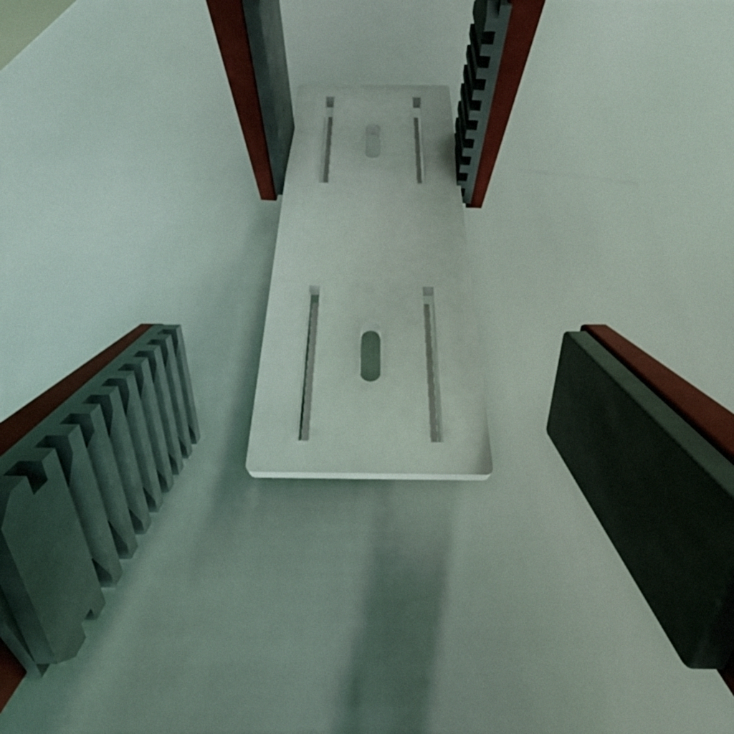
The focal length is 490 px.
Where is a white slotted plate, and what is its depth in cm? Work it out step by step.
Pixel: (363, 236)
Edge pixels: (271, 280), (471, 282)
Size in pixels = √((471 - 271)² + (282 - 280)²) = 200 px
Real size ≈ 4.0 cm
Distance = focal length × real size / size in pixels = 490 × 4.0 / 200 = 9.8 cm
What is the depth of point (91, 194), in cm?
16.2
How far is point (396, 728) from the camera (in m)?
0.091
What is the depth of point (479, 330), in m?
0.135
